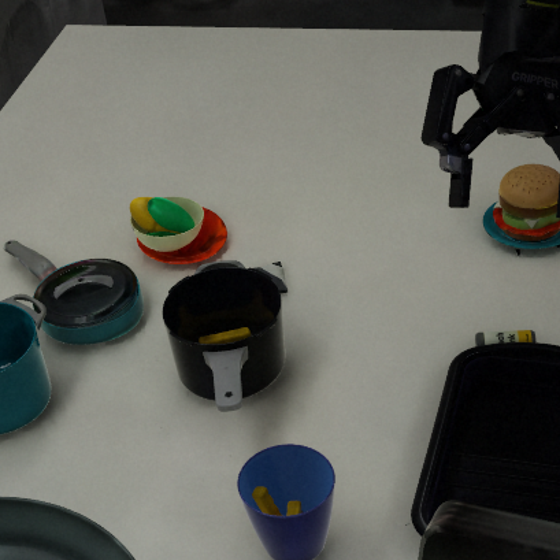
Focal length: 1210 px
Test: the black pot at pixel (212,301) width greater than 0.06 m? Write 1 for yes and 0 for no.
1
